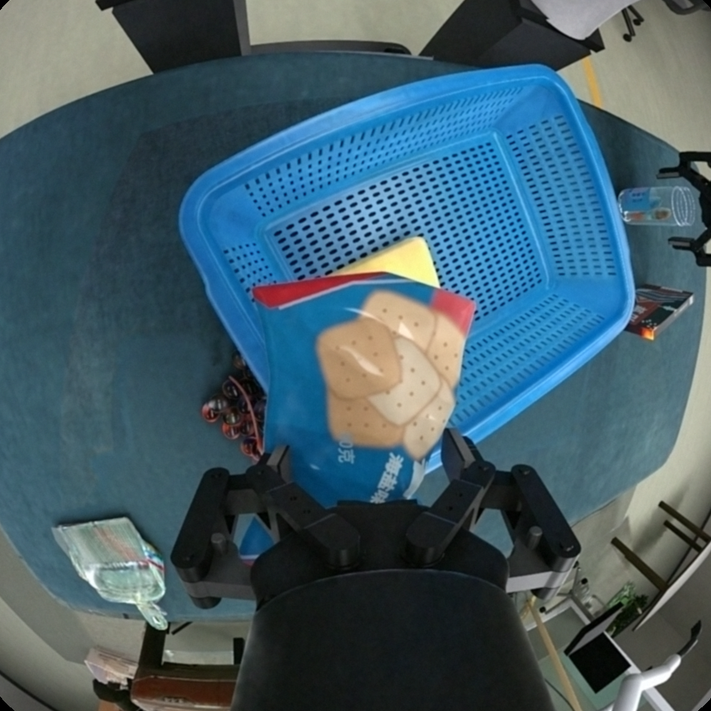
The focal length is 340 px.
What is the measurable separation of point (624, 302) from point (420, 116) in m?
0.27

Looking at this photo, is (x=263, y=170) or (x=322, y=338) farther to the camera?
(x=263, y=170)

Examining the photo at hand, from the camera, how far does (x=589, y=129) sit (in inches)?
8.29

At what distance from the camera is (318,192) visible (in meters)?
0.27

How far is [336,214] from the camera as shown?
0.935ft

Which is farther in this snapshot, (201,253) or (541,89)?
(541,89)

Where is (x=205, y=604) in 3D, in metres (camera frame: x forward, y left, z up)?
(0.088, 0.052, -0.086)

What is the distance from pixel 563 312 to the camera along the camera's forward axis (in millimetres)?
309

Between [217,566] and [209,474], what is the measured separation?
0.156ft

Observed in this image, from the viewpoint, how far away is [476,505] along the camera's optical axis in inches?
4.61

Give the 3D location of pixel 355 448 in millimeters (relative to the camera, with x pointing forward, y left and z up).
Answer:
(153, 0, -43)

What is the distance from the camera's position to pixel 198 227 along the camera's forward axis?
178 millimetres

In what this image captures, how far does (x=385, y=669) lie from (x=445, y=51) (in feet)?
2.48

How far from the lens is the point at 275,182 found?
21.2 cm

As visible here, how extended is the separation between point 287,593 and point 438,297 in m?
0.13

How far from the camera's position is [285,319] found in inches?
6.23

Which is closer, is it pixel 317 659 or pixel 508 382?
pixel 317 659
